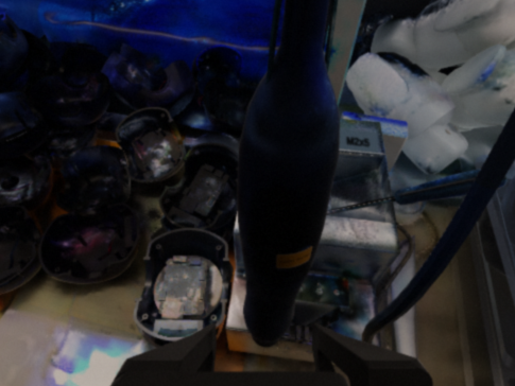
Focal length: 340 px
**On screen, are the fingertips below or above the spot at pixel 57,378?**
In the photo, the fingertips are above the spot at pixel 57,378.

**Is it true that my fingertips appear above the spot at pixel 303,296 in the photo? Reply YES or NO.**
NO.

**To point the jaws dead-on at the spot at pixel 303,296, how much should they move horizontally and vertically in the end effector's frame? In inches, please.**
The gripper should go 1.4 inches to the right and 0.8 inches down.

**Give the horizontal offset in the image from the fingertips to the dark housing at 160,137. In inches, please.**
Close to 5.3 inches to the left.

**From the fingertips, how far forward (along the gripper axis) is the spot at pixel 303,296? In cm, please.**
Roughly 8.8 centimetres.

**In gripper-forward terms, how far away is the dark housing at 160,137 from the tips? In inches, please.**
It's 12.3 inches.

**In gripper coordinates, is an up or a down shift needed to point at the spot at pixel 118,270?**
In the gripper's own frame, the vertical direction toward the spot at pixel 118,270 is down.

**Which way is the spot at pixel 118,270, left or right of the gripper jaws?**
Should be left.

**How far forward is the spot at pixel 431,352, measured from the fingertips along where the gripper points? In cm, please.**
The spot at pixel 431,352 is 14.4 centimetres ahead.

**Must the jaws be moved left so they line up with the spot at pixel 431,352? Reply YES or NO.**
NO.

